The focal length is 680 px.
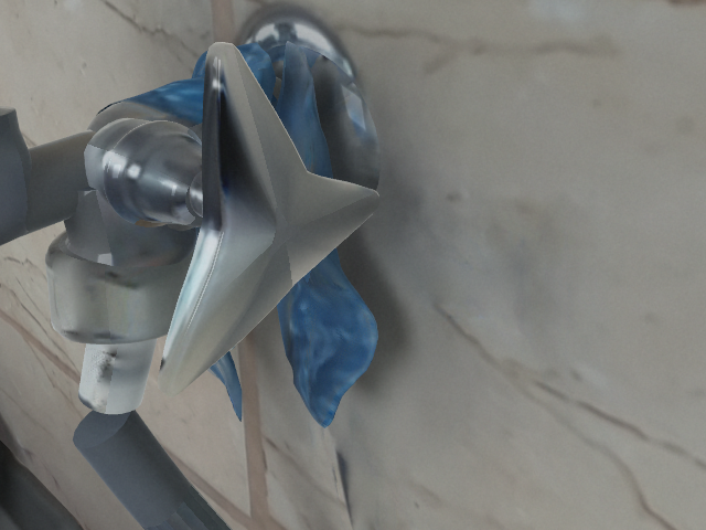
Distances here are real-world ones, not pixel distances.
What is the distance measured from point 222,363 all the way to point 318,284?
0.060 meters

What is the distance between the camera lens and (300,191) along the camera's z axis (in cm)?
12.3

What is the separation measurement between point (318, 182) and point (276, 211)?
0.011 m

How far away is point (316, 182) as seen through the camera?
12.5 centimetres

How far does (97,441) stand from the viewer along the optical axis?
0.175 meters

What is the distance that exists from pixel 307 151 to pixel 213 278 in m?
0.062

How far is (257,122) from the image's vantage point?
0.112m

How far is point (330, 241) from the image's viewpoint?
13.4 cm

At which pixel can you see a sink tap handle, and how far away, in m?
(250, 219), 0.116 m

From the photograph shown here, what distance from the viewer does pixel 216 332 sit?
0.396 ft

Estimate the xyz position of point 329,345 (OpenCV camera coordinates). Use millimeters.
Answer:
(-6, 21, 180)

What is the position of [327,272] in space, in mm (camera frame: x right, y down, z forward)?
(-7, 2, 176)

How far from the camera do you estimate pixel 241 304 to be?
12.2 centimetres

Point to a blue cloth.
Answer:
(327, 352)

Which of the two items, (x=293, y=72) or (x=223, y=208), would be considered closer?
(x=223, y=208)

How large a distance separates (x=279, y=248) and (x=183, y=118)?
0.167 feet

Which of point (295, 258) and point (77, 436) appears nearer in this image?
point (295, 258)

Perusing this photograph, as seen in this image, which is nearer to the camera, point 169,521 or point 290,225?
point 290,225

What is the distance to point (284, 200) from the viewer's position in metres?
0.120
